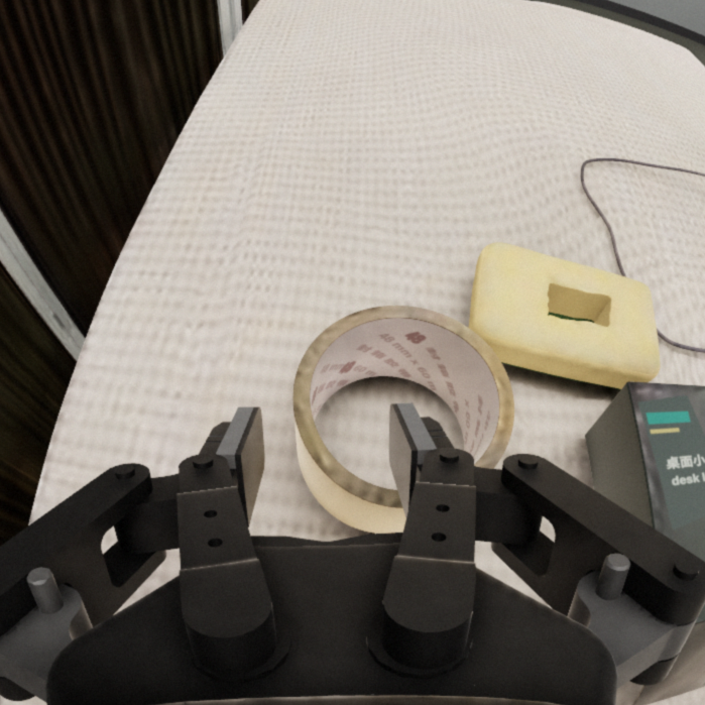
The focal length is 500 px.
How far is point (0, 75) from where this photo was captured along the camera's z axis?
1.403 ft

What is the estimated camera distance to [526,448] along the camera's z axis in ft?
0.800

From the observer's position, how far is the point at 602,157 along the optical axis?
1.267 ft

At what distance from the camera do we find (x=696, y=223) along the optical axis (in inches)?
13.94

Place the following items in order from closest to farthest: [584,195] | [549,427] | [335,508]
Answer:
1. [335,508]
2. [549,427]
3. [584,195]

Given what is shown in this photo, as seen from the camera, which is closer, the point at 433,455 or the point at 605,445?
the point at 433,455

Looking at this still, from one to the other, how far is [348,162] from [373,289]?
12.2 cm

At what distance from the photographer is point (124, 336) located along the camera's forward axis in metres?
0.266

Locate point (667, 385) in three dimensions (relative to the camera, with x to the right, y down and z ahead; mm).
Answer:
(138, 14, 187)

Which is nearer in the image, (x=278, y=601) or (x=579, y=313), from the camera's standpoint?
(x=278, y=601)

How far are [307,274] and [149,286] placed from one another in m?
0.098

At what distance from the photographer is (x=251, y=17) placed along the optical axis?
0.514 meters

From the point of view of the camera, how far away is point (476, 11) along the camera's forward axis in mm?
558

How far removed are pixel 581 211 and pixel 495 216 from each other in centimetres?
7.7

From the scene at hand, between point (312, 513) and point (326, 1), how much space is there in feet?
2.063

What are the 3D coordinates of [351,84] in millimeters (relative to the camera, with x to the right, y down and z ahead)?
(1, -251, 416)

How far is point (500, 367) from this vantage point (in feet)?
0.664
